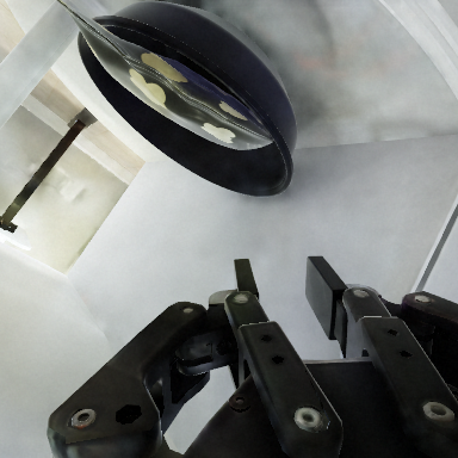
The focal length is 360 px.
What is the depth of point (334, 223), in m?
0.240
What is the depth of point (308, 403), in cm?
7.4
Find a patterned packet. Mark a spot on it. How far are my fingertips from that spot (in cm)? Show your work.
Where the fingertips would meet: at (277, 277), depth ≈ 17.2 cm
Patterned packet: at (230, 127), depth ≈ 16.8 cm
Ahead = object depth − fingertip depth = 16.8 − 17.2 = -0.4 cm
Right of the fingertips ≈ -2.2 cm
Down from the fingertips ≈ -7.0 cm
Distance = √(ahead² + right² + down²) = √((-0.4)² + (-2.2)² + (-7.0)²) = 7.3 cm
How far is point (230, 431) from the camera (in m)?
0.076
